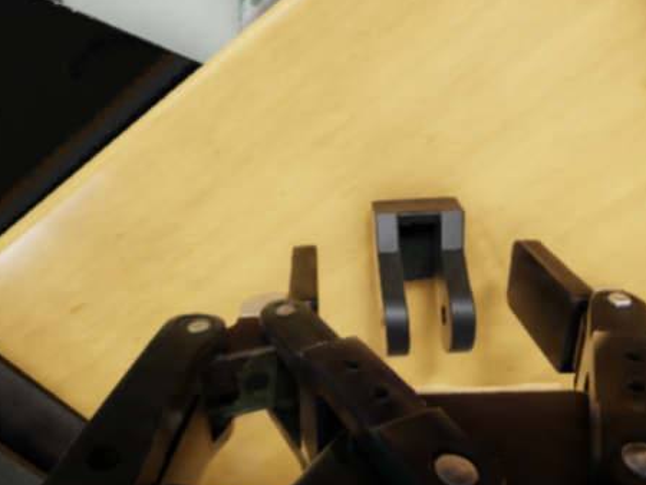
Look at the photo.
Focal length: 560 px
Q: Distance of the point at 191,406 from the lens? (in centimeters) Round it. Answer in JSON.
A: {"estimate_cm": 10}
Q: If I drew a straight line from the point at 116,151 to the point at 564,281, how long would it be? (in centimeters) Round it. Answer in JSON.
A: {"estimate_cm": 14}
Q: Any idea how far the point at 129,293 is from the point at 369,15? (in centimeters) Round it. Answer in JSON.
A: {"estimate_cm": 12}
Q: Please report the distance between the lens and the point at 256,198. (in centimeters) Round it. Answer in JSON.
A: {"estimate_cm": 19}
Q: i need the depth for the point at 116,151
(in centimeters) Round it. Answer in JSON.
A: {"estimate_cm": 18}
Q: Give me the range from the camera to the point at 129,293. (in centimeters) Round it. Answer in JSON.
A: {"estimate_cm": 20}
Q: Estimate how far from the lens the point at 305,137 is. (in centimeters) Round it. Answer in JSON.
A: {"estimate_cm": 18}
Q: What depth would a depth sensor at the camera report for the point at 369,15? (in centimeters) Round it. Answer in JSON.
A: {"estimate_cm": 17}
